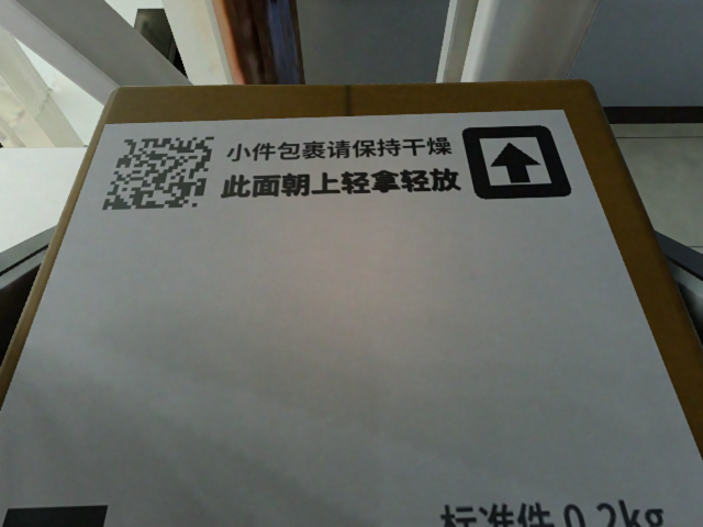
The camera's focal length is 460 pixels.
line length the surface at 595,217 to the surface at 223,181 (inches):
2
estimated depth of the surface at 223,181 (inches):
3
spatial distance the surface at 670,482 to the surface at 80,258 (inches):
3
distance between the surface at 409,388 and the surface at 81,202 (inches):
2
